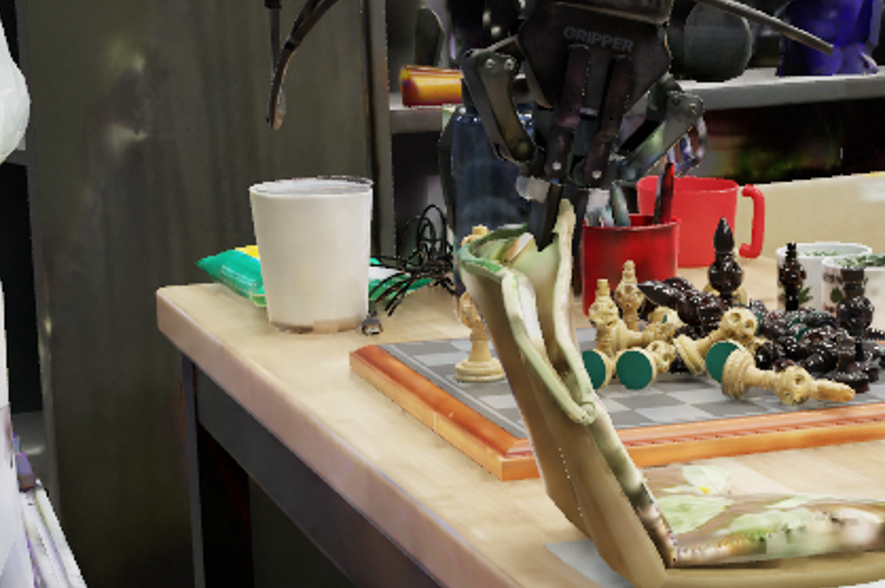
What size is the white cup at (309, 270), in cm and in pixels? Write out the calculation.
True size ~ 11.8 cm
Edge pixels: (308, 333), (311, 194)
Apparent size = sqrt((311 - 308)**2 + (333 - 194)**2) = 139 px
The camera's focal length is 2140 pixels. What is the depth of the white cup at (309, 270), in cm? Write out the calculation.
Depth = focal length * true size / apparent size = 2140 * 11.8 / 139 = 181.7 cm
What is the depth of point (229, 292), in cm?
202.5
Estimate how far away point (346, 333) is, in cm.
179.8
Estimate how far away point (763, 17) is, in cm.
105.8
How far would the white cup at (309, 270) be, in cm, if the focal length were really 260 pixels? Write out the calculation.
Depth = focal length * true size / apparent size = 260 * 11.8 / 139 = 22.1 cm
